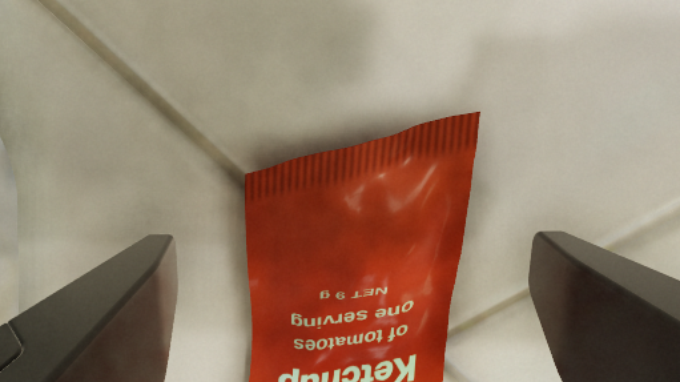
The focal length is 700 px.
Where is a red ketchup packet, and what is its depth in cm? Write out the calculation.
Pixel: (383, 257)
Endpoints: (247, 254), (460, 254)
Apparent span = 460 - 247 = 213 px
True span ~ 3.5 cm
Depth = focal length * true span / apparent span = 700 * 3.5 / 213 = 11.5 cm
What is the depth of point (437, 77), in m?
0.103
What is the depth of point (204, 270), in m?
0.124
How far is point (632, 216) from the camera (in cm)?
11.7
